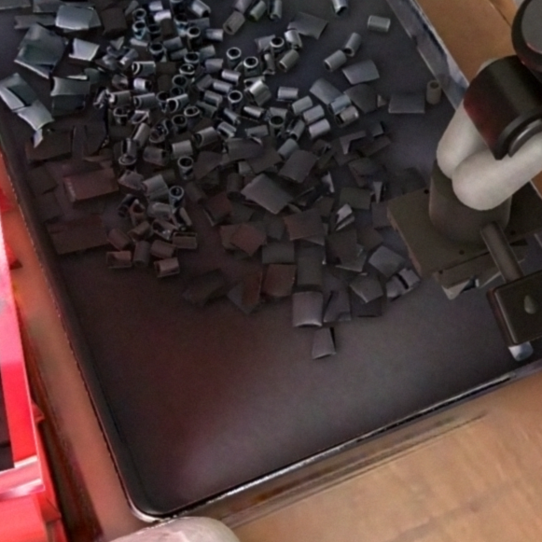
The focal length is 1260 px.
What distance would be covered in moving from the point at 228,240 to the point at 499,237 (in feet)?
0.904

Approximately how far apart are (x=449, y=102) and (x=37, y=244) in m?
0.379

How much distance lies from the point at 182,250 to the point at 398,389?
220mm

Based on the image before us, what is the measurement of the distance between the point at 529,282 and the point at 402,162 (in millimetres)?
284

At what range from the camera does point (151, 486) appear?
37.30 inches

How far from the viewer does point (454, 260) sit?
34.12 inches

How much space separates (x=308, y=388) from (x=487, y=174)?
25.6cm

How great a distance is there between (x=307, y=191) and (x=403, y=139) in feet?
0.340

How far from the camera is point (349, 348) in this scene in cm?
99.7

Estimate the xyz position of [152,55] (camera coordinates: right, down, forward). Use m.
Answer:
(-0.106, -0.194, 1.156)

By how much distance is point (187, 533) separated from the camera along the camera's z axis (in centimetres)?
89.2

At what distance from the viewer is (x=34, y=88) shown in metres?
1.163

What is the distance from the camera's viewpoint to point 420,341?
996 millimetres

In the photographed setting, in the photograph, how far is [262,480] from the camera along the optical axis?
916 mm

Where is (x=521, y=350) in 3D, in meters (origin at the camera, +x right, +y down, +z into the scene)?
(0.194, 0.062, 0.968)

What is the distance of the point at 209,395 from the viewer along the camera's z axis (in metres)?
0.985

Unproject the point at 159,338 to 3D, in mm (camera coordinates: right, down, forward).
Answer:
(-87, 53, 1015)

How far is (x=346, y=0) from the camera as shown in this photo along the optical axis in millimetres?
1181
